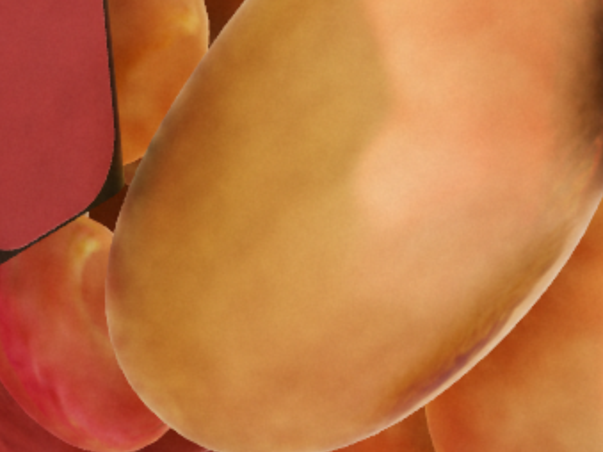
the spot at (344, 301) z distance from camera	0.15 m
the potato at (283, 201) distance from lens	0.15 m
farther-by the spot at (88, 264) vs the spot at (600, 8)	0.06 m
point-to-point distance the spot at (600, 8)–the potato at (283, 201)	0.05 m
